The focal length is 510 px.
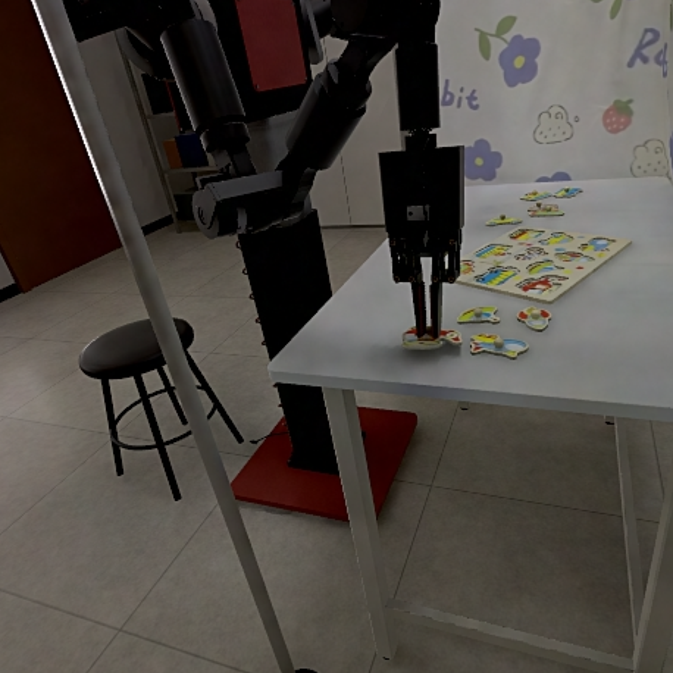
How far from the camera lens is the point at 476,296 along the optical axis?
79.4 centimetres

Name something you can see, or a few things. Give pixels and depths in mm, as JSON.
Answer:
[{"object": "cream wooden vehicle puzzle board", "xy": [567, 259], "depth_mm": 857}]

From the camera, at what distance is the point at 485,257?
3.028 ft

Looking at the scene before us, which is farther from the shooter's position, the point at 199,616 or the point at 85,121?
the point at 199,616

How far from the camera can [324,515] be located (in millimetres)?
1386

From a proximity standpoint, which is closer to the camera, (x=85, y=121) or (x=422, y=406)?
(x=85, y=121)

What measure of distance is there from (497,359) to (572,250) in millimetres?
384

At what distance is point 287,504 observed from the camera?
4.690 feet

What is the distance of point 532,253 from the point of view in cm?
90.6

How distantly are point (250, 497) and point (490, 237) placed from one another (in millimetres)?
980

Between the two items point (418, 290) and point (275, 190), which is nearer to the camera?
point (418, 290)

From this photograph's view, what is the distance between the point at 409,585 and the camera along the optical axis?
1.187 m

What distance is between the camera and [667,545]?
0.636 meters

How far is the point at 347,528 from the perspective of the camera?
1.370 metres

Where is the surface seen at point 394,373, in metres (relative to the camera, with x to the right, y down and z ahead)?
(0.076, 0.046, 0.634)

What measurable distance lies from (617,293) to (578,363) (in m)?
0.214

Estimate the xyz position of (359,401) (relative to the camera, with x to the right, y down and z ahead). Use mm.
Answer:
(92, 239, 1875)

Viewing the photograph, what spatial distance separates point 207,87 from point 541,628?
117.2 centimetres
